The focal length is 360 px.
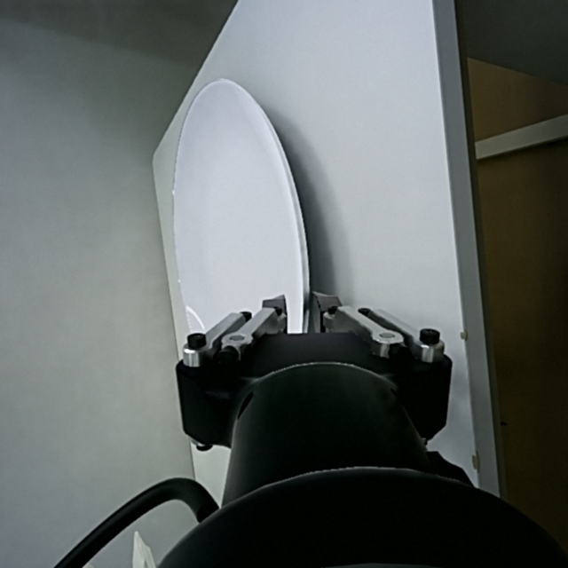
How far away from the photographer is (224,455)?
0.508 m

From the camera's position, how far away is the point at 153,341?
0.668 meters

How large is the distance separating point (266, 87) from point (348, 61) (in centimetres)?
9.8

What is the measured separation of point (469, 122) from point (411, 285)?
0.101 metres

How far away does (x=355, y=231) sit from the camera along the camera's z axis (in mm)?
215

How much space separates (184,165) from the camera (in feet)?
1.366

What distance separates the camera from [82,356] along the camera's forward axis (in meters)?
0.612

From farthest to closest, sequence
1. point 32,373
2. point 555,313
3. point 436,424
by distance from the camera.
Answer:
point 555,313, point 32,373, point 436,424

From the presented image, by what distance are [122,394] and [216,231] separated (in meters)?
0.411

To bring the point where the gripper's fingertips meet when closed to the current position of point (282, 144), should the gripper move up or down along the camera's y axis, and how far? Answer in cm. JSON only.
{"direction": "up", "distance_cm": 11.4}

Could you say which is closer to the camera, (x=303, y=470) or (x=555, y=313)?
(x=303, y=470)

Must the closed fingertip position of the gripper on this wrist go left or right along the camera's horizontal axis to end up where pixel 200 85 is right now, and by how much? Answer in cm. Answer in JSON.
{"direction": "left", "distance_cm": 10.3}

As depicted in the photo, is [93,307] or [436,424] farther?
[93,307]

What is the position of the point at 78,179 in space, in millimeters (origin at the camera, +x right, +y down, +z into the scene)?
(-346, -176, 611)

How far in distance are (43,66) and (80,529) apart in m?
0.767

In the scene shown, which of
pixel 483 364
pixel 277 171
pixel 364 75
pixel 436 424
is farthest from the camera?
pixel 277 171

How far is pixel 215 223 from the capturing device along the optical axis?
1.313 feet

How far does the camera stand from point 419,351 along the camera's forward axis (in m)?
0.121

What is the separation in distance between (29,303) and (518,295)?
988mm

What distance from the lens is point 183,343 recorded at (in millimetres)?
641

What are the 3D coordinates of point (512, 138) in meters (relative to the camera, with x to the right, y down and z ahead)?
(0.497, -0.318, 0.788)

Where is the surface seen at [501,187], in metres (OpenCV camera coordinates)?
(0.508, -0.225, 0.845)

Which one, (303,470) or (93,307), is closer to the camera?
(303,470)

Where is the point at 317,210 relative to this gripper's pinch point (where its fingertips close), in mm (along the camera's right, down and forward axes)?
(14, -59, 5)

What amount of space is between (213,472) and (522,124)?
0.930 metres

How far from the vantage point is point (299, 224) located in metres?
0.214

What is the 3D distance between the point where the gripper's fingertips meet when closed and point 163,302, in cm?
49.7
